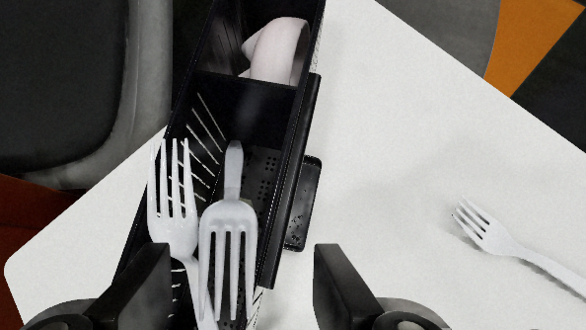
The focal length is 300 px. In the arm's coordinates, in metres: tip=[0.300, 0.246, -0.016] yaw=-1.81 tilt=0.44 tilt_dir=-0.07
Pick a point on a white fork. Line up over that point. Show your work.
White fork: at (229, 209)
Spot straight below the gripper: (250, 267)
Error right in the picture ≈ -0.011 m
Error up in the picture ≈ 0.025 m
Picture right, in the arm's axes = (cos(yaw), sin(yaw)) = (cos(-1.81), sin(-1.81)) = (-0.237, -0.972)
Picture up, in the arm's axes = (-sin(yaw), cos(yaw)) = (0.972, -0.237)
Move = error right × picture right + error up × picture up = -0.011 × (-0.237, -0.972) + 0.025 × (0.972, -0.237) = (0.027, 0.005) m
New position = tip + move = (0.300, 0.246) + (0.027, 0.005) = (0.327, 0.251) m
Length of the move = √(0.027² + 0.005²) = 0.027 m
Lined up before the move (within 0.02 m)? 0.027 ≥ 0.02, so no
